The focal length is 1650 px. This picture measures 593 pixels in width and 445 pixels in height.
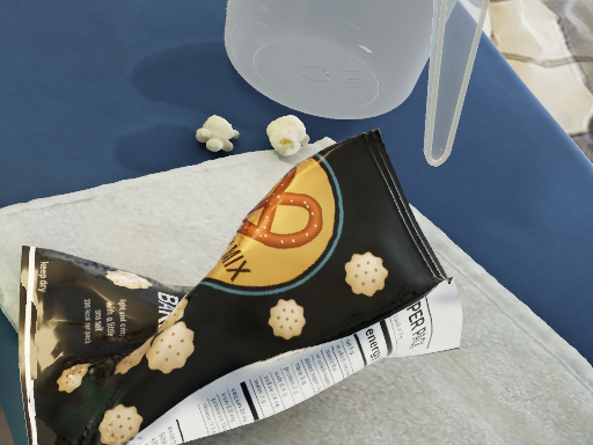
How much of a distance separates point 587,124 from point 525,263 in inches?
26.23

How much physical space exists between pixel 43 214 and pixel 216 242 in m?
0.078

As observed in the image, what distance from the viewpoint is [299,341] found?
0.617 m

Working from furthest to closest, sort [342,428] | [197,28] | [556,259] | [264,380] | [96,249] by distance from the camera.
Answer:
[197,28] > [556,259] > [96,249] > [342,428] > [264,380]

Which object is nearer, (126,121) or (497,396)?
(497,396)

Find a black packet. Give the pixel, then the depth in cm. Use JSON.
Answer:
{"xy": [238, 349], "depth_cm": 61.5}

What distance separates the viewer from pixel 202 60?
881 mm

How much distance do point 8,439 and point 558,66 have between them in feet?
1.941

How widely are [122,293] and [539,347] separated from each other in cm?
19.9

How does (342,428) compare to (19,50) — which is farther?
(19,50)

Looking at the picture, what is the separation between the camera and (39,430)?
2.049ft

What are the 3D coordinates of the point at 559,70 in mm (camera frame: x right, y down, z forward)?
(235, -136, 1474)

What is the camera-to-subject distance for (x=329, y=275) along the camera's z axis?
0.619 meters

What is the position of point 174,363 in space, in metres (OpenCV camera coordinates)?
(-0.045, 0.052, 0.606)

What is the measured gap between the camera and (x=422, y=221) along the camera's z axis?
80.2 cm

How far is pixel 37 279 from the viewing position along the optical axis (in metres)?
0.671

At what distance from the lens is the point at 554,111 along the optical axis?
144.1 centimetres

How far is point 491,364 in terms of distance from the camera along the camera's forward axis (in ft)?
2.383
